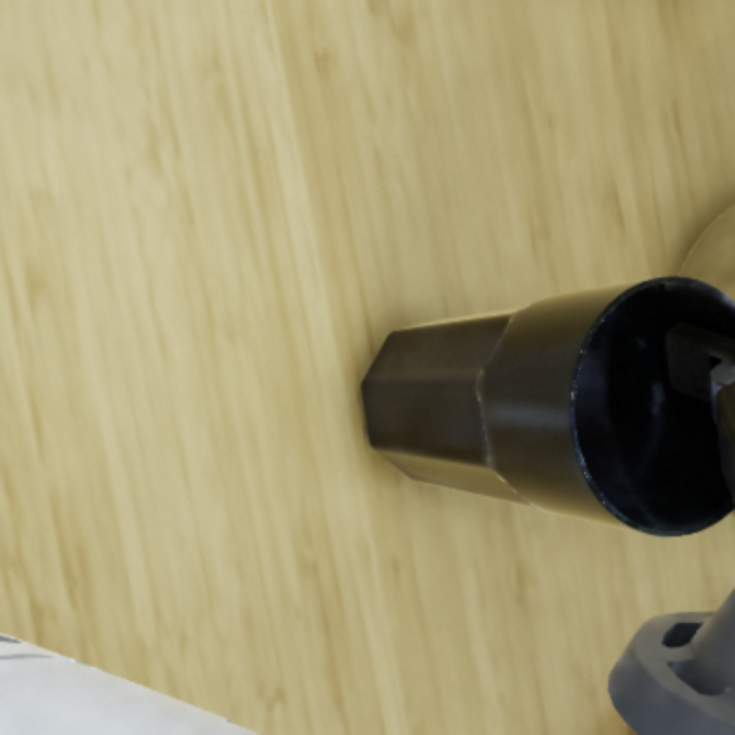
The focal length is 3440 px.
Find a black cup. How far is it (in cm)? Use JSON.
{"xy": [546, 397], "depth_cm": 100.6}
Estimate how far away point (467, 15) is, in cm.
113.3
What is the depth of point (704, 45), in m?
1.193
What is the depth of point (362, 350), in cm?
111.2
